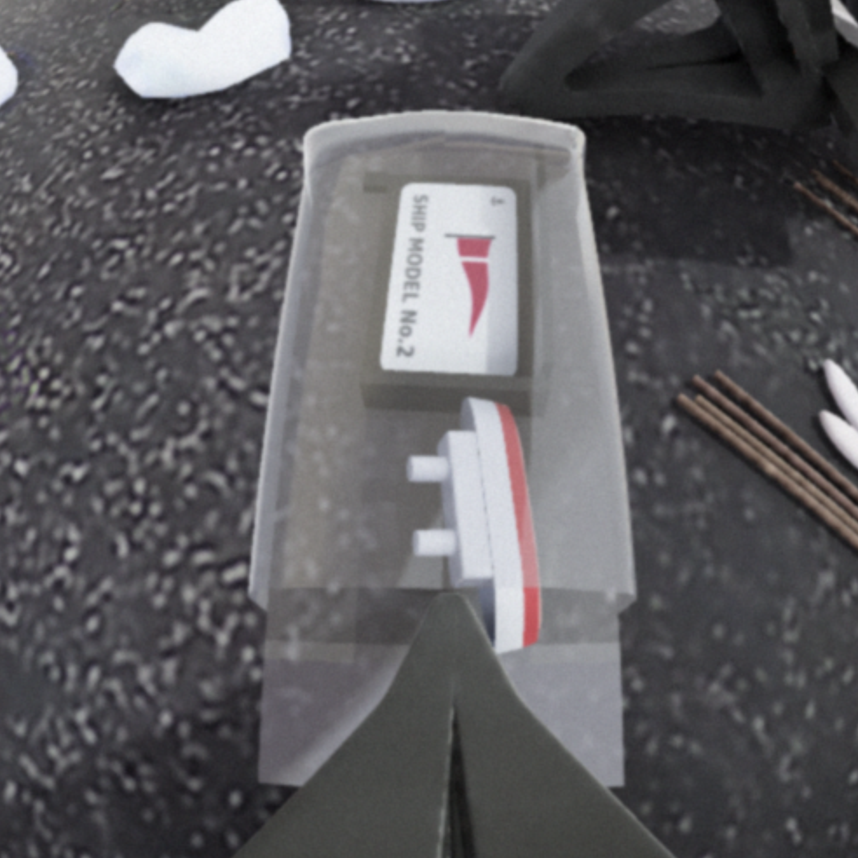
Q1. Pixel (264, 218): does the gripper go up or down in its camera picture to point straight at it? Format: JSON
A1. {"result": "up"}

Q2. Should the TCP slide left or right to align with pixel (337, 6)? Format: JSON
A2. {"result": "left"}

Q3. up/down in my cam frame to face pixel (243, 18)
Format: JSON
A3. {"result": "up"}

